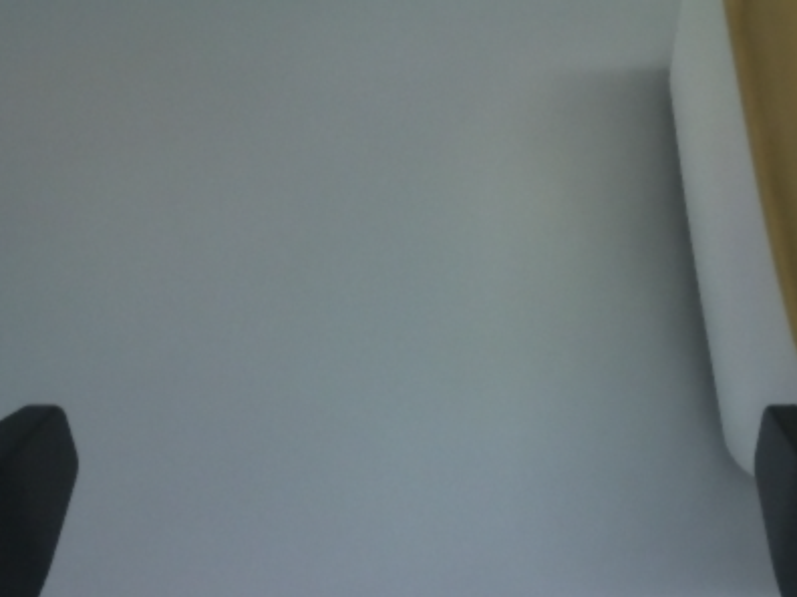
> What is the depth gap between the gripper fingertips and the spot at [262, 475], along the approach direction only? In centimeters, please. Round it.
22cm
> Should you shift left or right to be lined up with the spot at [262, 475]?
left
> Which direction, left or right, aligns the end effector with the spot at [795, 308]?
right
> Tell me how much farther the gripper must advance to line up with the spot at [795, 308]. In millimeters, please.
154mm
